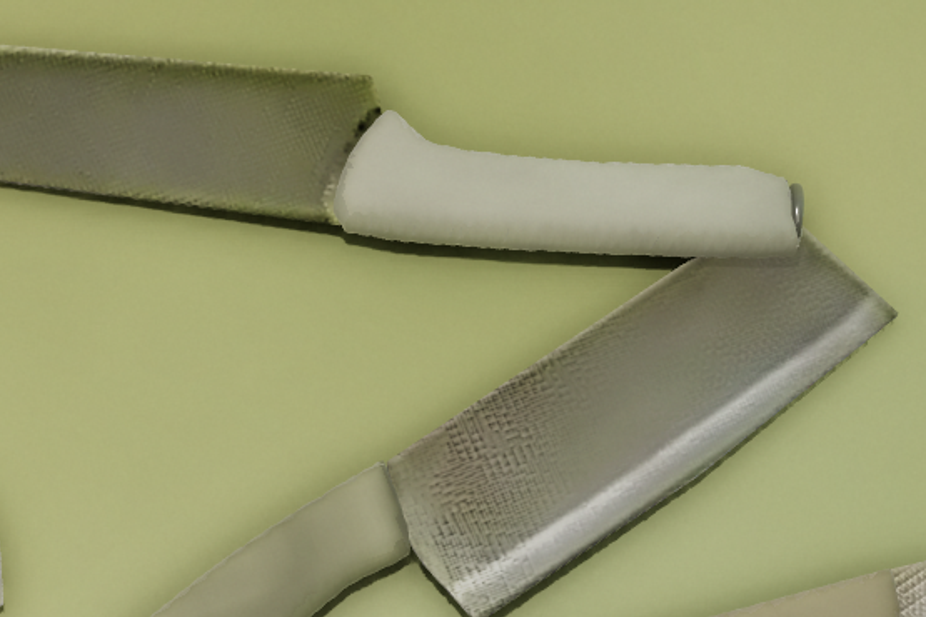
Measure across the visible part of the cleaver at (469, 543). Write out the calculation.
Physical size ≈ 5.2 cm
Edge pixels: (408, 446), (507, 603)
Apparent size = √((507 − 408)² + (603 − 446)²) = 186 px
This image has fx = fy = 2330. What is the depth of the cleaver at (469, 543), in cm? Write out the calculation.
Depth = focal length × physical size / apparent size = 2330 × 5.2 / 186 = 65.1 cm
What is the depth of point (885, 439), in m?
0.65
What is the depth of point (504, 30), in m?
0.70
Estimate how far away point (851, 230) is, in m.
0.68
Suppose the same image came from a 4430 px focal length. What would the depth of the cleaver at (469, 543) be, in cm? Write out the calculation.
Depth = focal length × physical size / apparent size = 4430 × 5.2 / 186 = 123.8 cm
